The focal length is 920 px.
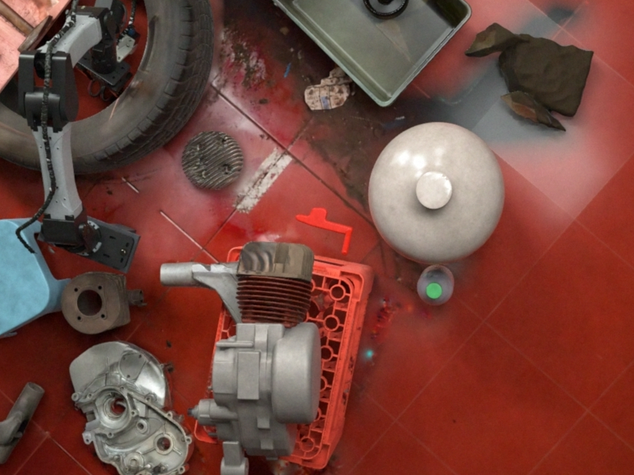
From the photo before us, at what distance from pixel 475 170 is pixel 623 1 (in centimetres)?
63.6

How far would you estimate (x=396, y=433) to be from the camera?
2099 mm

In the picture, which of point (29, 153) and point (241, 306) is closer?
point (241, 306)

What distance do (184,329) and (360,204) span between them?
1.666 ft

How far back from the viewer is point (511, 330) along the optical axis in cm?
205.2

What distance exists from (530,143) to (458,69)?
231 millimetres

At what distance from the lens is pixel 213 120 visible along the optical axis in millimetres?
2144

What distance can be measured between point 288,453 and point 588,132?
0.948 m

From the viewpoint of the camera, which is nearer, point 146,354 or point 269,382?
point 269,382

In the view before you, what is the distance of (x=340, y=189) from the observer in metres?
2.102

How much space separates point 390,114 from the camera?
2.080 metres

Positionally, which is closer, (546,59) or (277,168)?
(546,59)

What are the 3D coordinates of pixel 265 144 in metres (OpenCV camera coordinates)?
(-0.118, -0.215, 2.126)

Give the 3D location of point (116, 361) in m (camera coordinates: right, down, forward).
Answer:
(-0.469, 0.289, 2.151)

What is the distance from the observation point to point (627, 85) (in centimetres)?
199.8

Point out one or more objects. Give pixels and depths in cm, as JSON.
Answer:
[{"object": "grey scooter engine", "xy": [255, 403], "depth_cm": 166.7}, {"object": "silver crankcase cover", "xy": [138, 428], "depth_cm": 214.1}, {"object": "red bottle crate", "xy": [311, 457], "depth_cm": 186.4}, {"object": "large car tyre", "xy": [172, 73], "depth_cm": 193.7}]

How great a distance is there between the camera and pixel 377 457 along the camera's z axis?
210.7cm

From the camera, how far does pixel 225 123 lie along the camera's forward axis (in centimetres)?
214.0
